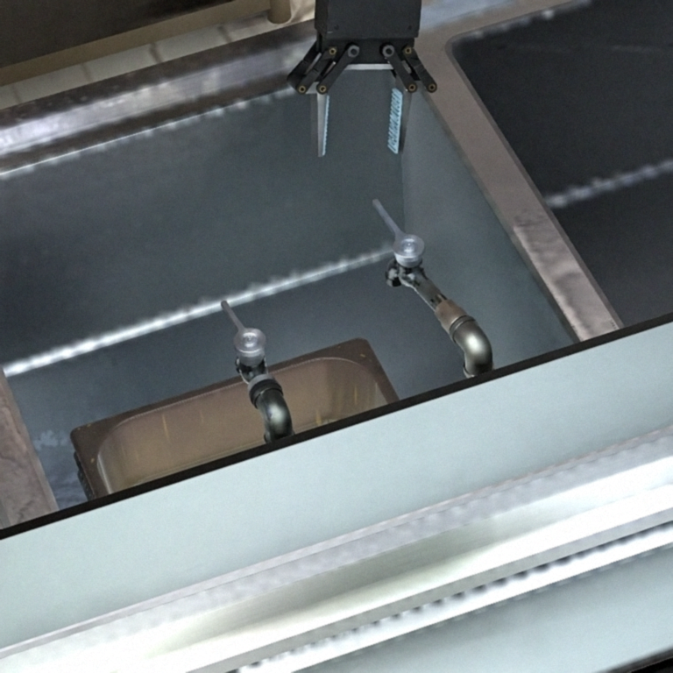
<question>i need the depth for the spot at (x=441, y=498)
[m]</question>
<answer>The distance between the lens and the spot at (x=441, y=498) is 2.25 m.</answer>
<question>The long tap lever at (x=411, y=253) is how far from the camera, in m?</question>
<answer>Looking through the camera, the long tap lever at (x=411, y=253) is about 2.46 m away.</answer>
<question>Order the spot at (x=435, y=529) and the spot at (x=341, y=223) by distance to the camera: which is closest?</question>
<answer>The nearer to the camera, of the spot at (x=435, y=529) and the spot at (x=341, y=223), is the spot at (x=435, y=529).</answer>
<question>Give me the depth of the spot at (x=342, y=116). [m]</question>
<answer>The z-distance from the camera to the spot at (x=342, y=116) is 2.92 m.</answer>
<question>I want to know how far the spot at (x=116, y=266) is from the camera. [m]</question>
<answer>Along the camera's viewing axis, the spot at (x=116, y=266) is 2.95 m out.</answer>
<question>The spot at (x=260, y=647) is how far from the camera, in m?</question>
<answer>The depth of the spot at (x=260, y=647) is 2.12 m.</answer>
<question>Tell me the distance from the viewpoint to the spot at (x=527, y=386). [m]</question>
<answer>The camera sees the spot at (x=527, y=386) at a depth of 2.32 m.</answer>
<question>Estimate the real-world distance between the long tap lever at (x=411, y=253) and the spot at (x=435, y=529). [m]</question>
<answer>Straight-line distance, the long tap lever at (x=411, y=253) to the spot at (x=435, y=529): 0.38 m.</answer>
